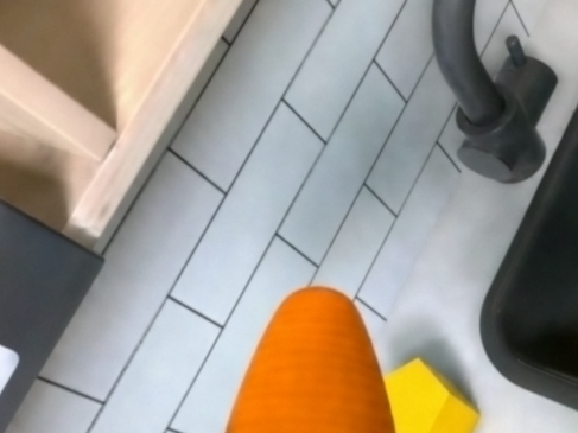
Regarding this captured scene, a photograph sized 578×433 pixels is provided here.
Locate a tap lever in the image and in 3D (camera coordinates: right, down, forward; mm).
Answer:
[534,64], at (131, -81, 406)

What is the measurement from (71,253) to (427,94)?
28.2 centimetres

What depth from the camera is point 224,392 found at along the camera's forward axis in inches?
13.97

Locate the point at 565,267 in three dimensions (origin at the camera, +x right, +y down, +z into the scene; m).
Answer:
(0.152, 0.028, 0.417)

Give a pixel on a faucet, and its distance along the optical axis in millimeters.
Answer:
(461, 46), 355 millimeters

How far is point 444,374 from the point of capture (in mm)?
395

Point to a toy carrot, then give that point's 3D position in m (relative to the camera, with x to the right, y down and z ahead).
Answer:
[317,418], at (0.005, 0.035, 0.133)

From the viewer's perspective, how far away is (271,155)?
34.2 centimetres

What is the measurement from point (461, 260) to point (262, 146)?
146 millimetres

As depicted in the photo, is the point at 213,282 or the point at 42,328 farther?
the point at 213,282

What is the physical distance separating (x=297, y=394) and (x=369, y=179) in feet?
0.865

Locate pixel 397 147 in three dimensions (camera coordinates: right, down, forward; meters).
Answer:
(0.057, -0.036, 0.402)

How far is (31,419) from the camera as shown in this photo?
289mm

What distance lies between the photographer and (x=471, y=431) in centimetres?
36.9

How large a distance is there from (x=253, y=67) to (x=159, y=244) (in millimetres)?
83

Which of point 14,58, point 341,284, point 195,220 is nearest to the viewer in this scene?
point 14,58

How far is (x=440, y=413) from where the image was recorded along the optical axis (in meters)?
0.345

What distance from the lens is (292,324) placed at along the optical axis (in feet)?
0.488

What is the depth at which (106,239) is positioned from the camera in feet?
0.965

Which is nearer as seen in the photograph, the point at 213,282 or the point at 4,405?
the point at 4,405
